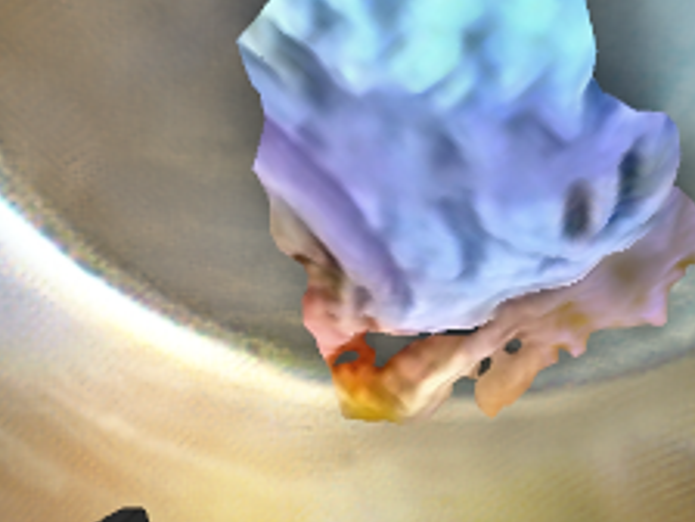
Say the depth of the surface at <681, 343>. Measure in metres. around 0.228 metres
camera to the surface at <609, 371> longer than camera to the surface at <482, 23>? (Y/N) Y
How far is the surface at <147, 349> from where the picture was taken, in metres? around 0.237 metres
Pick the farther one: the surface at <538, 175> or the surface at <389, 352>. the surface at <389, 352>
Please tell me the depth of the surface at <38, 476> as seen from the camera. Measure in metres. around 0.226 metres
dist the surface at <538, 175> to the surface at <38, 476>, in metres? around 0.141 metres
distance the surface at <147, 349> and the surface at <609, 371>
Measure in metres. around 0.119 metres
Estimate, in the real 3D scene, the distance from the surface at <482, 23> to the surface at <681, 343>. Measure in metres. around 0.116 metres
